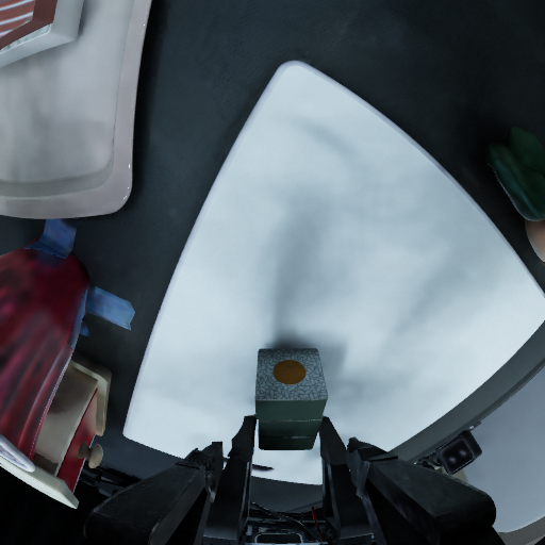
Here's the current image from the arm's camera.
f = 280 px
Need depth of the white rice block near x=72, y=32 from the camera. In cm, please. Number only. 6.7
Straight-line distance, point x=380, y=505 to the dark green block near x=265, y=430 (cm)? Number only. 8.3
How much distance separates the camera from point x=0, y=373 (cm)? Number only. 6.4
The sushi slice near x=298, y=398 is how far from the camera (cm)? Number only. 12.7
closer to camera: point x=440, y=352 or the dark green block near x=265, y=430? dark green block near x=265, y=430
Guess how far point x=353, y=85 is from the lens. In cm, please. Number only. 9.6
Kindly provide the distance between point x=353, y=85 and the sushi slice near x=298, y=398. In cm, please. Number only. 14.8
